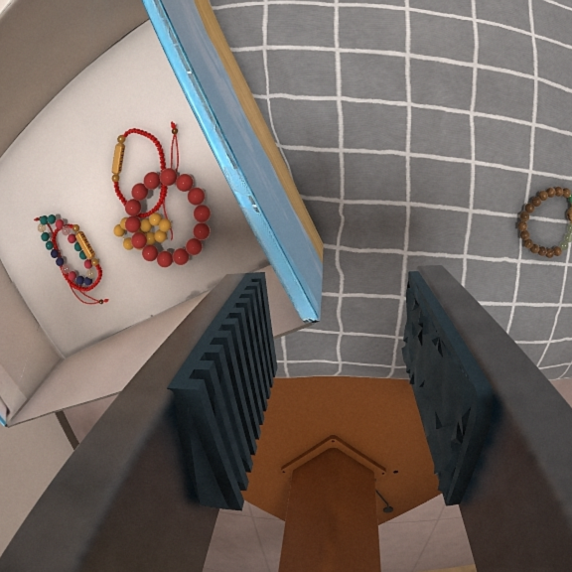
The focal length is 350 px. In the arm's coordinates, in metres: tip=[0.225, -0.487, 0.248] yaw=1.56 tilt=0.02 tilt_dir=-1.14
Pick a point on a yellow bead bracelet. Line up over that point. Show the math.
Yellow bead bracelet: pixel (155, 217)
Spot straight below the gripper: (340, 203)
Gap right in the picture: about -0.142 m
Gap up in the picture: about 0.001 m
Picture right, in the arm's axes = (cos(yaw), sin(yaw)) = (cos(1.56), sin(1.56)) = (0.011, 1.000)
Picture up, in the arm's axes = (-sin(yaw), cos(yaw)) = (-1.000, 0.011)
Move = gap right * picture right + gap up * picture up = -0.142 * (0.011, 1.000) + 0.001 * (-1.000, 0.011) = (-0.003, -0.142) m
Target = tip + move = (0.225, -0.487) + (-0.003, -0.142) = (0.222, -0.629) m
Distance to move = sqrt((-0.003)^2 + (-0.142)^2) = 0.142 m
Lined up already (within 0.02 m)? 0.142 >= 0.02, so no
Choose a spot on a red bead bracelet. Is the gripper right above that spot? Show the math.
Red bead bracelet: pixel (193, 246)
Spot straight below the gripper: (340, 203)
Gap right in the picture: about -0.111 m
Gap up in the picture: about -0.023 m
Picture right, in the arm's axes = (cos(yaw), sin(yaw)) = (cos(1.56), sin(1.56)) = (0.011, 1.000)
Picture up, in the arm's axes = (-sin(yaw), cos(yaw)) = (-1.000, 0.011)
Move = gap right * picture right + gap up * picture up = -0.111 * (0.011, 1.000) + (-0.023) * (-1.000, 0.011) = (0.022, -0.111) m
Target = tip + move = (0.225, -0.487) + (0.022, -0.111) = (0.247, -0.598) m
Distance to move = sqrt(0.022^2 + (-0.111)^2) = 0.113 m
Lined up (within 0.02 m)? 0.113 >= 0.02, so no
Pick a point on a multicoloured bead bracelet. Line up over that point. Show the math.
Multicoloured bead bracelet: pixel (66, 269)
Spot straight below the gripper: (340, 203)
Gap right in the picture: about -0.256 m
Gap up in the picture: about -0.034 m
Picture right, in the arm's axes = (cos(yaw), sin(yaw)) = (cos(1.56), sin(1.56)) = (0.011, 1.000)
Picture up, in the arm's axes = (-sin(yaw), cos(yaw)) = (-1.000, 0.011)
Move = gap right * picture right + gap up * picture up = -0.256 * (0.011, 1.000) + (-0.034) * (-1.000, 0.011) = (0.031, -0.256) m
Target = tip + move = (0.225, -0.487) + (0.031, -0.256) = (0.256, -0.743) m
Distance to move = sqrt(0.031^2 + (-0.256)^2) = 0.258 m
Lined up already (within 0.02 m)? 0.258 >= 0.02, so no
